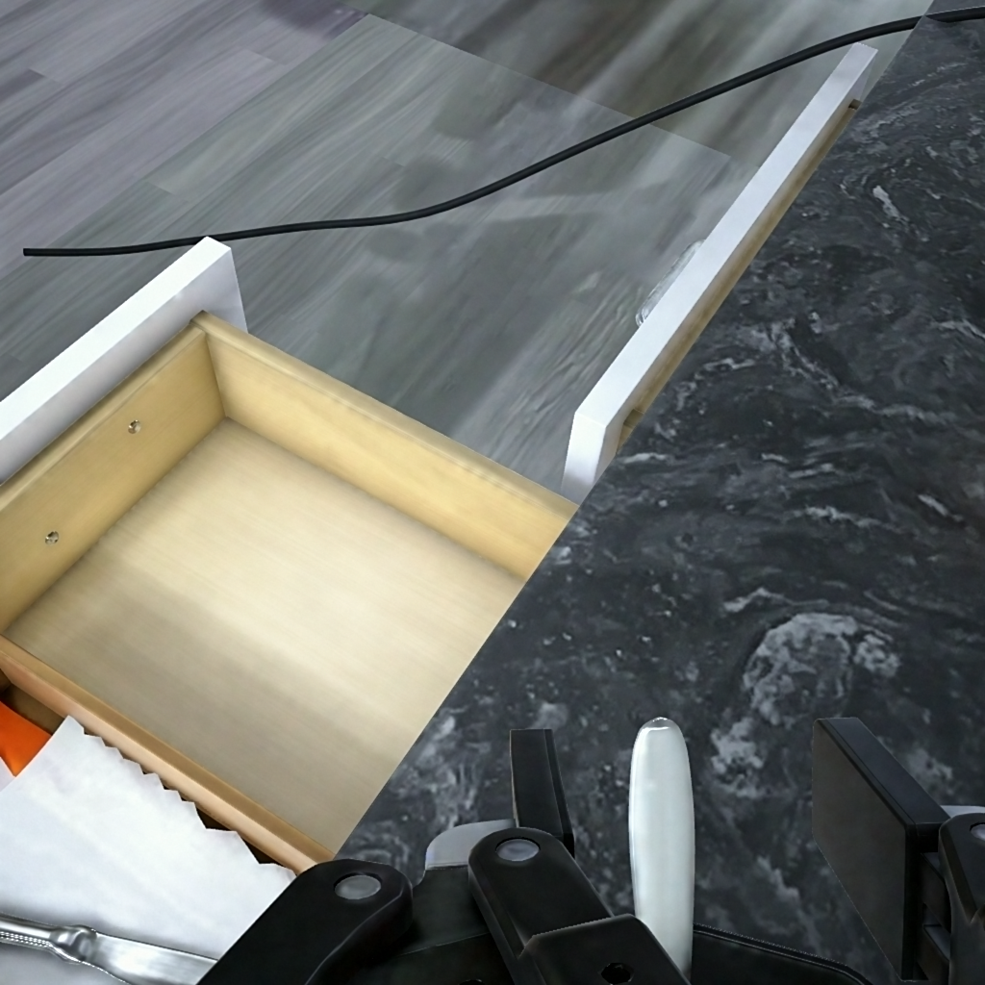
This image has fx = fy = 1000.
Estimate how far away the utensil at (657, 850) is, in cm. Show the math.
True span ≈ 1.4 cm
Edge pixels: (630, 850), (694, 850)
Span in the image = 694 − 630 = 64 px
Distance = focal length × true span ÷ span in the image = 1000 × 1.4 ÷ 64 = 21.9 cm
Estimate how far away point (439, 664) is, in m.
0.540
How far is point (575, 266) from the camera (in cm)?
179.0
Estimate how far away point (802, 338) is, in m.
0.489
